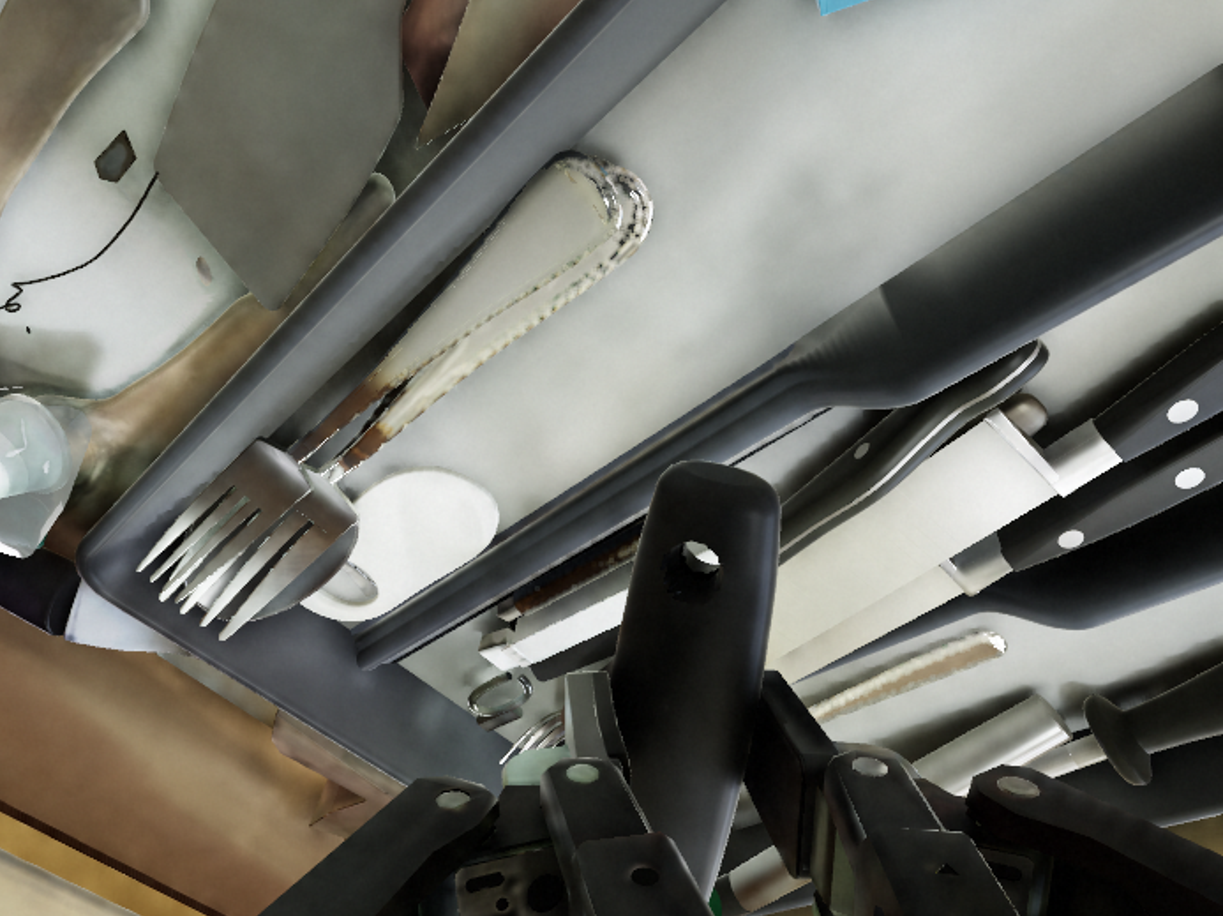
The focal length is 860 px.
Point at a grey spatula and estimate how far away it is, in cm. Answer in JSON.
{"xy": [293, 45], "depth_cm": 21.7}
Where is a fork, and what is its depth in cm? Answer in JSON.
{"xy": [547, 207], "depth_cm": 22.7}
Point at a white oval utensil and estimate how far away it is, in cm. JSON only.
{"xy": [450, 510], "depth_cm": 31.4}
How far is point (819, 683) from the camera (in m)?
0.36
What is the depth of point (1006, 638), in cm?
32.4
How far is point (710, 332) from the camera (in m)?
0.25
